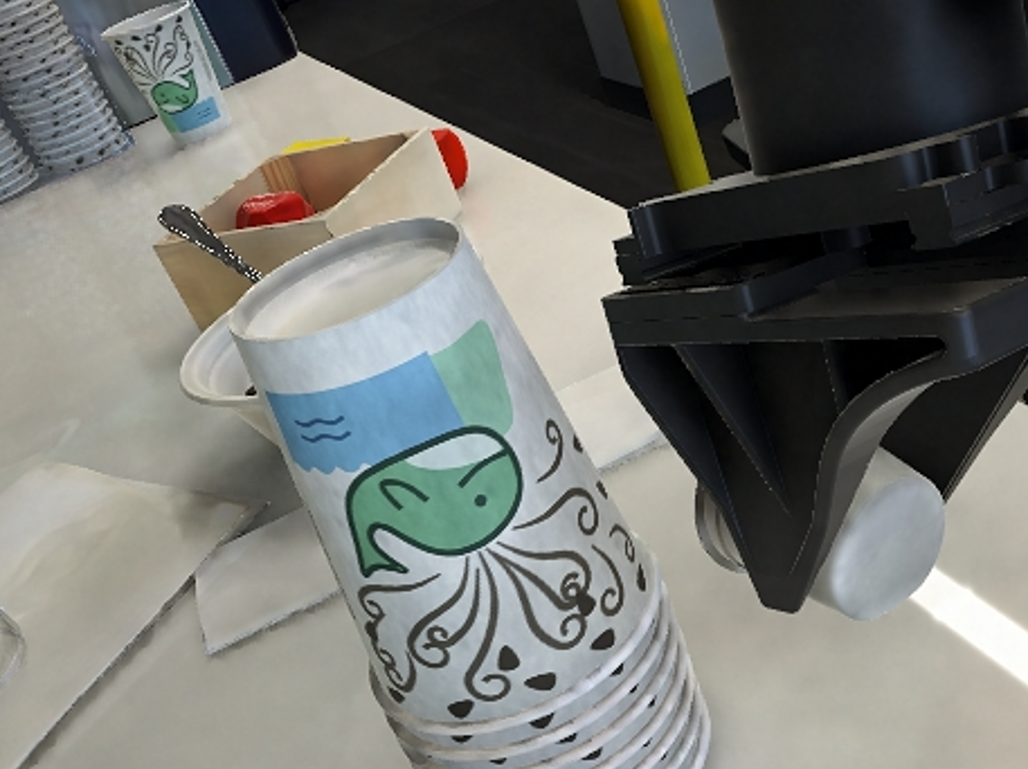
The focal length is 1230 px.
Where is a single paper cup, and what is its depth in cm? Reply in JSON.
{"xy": [140, 46], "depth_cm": 114.7}
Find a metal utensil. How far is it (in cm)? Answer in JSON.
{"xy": [187, 225], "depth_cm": 67.2}
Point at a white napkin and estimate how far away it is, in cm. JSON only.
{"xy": [273, 576], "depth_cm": 52.0}
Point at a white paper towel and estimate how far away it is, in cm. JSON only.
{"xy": [91, 574], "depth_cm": 56.4}
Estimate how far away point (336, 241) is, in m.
0.314
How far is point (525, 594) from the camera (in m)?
0.307
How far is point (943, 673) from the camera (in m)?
0.374
